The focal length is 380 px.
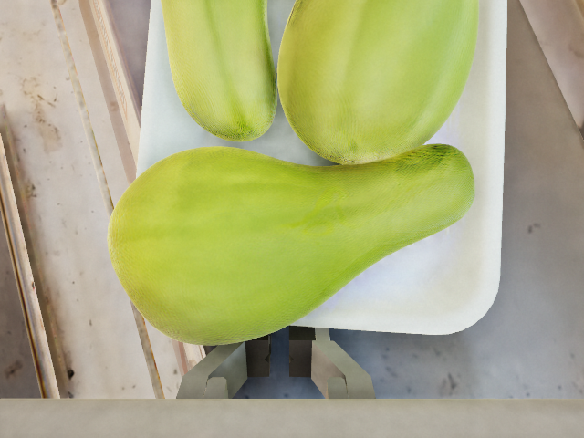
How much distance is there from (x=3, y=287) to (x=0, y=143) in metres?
0.132

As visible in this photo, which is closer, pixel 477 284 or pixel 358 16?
pixel 358 16

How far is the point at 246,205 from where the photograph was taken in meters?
0.111

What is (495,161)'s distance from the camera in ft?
0.445

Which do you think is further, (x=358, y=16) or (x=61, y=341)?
(x=61, y=341)

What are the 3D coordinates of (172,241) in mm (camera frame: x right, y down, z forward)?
(-34, 6, 109)

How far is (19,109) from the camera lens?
339 mm

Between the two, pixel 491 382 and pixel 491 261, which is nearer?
pixel 491 261

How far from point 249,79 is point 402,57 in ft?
0.164

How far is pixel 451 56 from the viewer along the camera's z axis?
0.109 m

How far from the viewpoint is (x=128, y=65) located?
17.9cm

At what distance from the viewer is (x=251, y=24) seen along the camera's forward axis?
0.130 metres

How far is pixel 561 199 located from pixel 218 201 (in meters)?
0.151

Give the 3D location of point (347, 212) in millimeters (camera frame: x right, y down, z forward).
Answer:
(17, -2, 116)

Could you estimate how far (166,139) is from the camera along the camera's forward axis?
0.158 metres

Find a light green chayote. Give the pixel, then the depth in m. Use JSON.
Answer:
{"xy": [214, 62], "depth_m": 0.123}

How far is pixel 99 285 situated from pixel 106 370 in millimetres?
67

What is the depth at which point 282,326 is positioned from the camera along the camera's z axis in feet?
0.403
